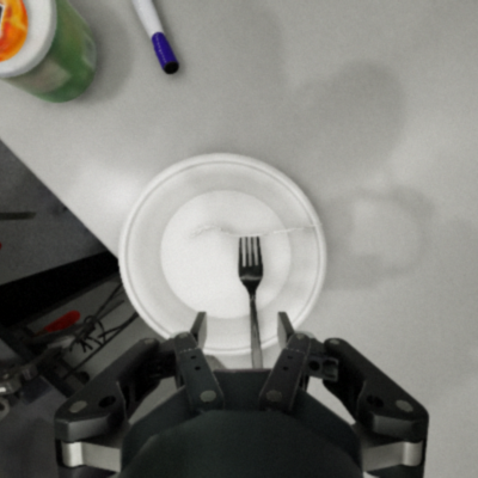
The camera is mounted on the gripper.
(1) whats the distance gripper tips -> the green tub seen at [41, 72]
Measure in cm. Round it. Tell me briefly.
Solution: Estimated at 28 centimeters.
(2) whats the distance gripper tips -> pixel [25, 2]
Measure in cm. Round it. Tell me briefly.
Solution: Estimated at 31 centimeters.
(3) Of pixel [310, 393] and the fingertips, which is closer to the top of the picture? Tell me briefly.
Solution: The fingertips are nearer the top of the picture than pixel [310, 393].
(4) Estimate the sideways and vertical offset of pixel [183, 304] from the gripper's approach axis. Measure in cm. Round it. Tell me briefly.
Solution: Move 7 centimeters to the left and 2 centimeters down.
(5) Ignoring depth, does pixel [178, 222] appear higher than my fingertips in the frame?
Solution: Yes.
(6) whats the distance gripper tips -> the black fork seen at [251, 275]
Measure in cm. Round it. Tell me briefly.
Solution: Estimated at 7 centimeters.
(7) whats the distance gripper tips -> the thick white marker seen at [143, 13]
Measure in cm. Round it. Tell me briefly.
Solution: Estimated at 31 centimeters.
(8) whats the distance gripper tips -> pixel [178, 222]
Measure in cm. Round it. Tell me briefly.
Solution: Estimated at 14 centimeters.
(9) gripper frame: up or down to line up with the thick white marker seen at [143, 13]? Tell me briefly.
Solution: Shift up.
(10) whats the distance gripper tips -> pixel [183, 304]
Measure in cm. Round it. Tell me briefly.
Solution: Estimated at 12 centimeters.
